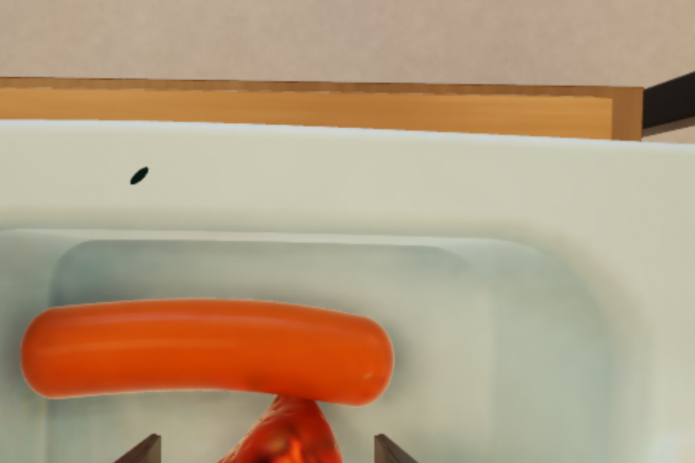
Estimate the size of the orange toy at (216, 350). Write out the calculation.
Actual span ≈ 10.6 cm
Endpoints: (20, 345), (394, 355)
Span in pixels = √((394 − 20)² + (355 − 345)²) = 374 px
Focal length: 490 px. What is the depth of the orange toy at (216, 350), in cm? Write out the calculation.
Depth = focal length × actual span / span in pixels = 490 × 10.6 / 374 = 13.9 cm
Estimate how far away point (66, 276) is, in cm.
16.3
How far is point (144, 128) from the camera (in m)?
0.10
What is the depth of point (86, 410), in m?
0.17
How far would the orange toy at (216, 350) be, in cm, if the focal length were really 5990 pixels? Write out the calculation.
Depth = focal length × actual span / span in pixels = 5990 × 10.6 / 374 = 169.8 cm
